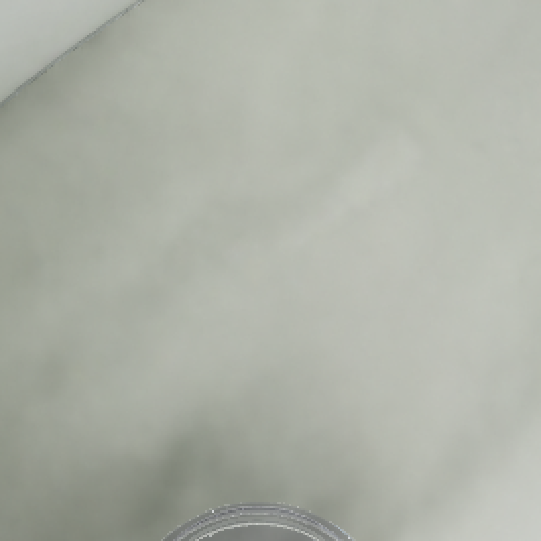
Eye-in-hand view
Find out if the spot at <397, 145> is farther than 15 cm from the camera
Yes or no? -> Yes
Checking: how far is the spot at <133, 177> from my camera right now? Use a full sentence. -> The spot at <133, 177> appears at a camera distance of 19.5 cm.
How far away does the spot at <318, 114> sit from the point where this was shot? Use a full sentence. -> The spot at <318, 114> lies at roughly 20.1 cm from the camera.
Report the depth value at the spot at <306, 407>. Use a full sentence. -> In this image, the depth of the spot at <306, 407> is roughly 18.2 cm.
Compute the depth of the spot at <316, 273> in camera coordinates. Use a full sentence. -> The camera sees the spot at <316, 273> at a depth of 19.1 cm.
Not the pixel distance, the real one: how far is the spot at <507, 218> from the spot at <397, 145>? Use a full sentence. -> The straight-line distance between the spot at <507, 218> and the spot at <397, 145> is 4.6 cm.
